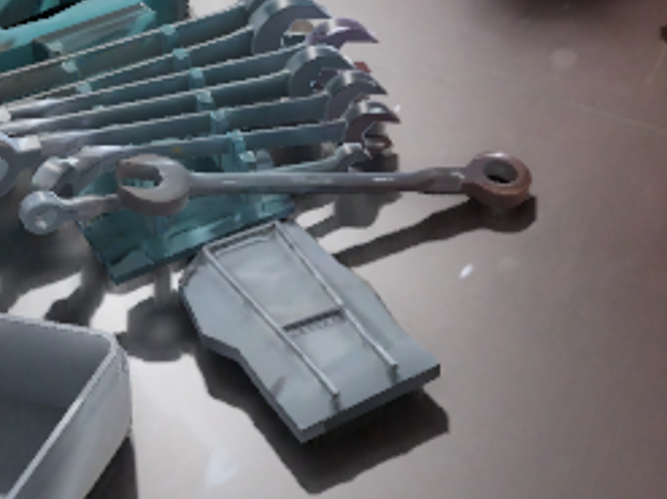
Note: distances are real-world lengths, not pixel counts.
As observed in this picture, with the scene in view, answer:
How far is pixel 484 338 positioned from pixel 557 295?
0.116 ft

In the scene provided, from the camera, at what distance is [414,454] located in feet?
2.362

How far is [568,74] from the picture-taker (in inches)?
34.05

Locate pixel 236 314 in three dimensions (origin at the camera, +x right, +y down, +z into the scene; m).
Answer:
(-0.034, 0.023, 0.746)

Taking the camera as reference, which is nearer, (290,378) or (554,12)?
(290,378)

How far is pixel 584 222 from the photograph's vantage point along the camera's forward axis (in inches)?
31.53

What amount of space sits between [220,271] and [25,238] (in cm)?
8.6

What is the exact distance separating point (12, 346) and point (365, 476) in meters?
0.128

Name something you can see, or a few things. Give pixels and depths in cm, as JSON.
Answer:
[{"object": "loose wrench", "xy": [492, 195], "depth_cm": 79.9}, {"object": "grey plastic plate", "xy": [282, 330], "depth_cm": 73.6}]

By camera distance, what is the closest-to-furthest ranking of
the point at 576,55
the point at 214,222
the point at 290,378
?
the point at 290,378
the point at 214,222
the point at 576,55

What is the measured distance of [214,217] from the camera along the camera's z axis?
0.798 metres

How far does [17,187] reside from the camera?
0.821m

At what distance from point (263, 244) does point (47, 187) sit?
0.263 feet

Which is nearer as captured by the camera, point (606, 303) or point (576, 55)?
point (606, 303)

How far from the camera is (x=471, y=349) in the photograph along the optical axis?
755 mm

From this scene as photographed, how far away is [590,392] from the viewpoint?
29.08 inches

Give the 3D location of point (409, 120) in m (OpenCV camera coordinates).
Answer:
(0.030, -0.052, 0.846)

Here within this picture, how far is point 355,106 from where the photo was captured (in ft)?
2.671
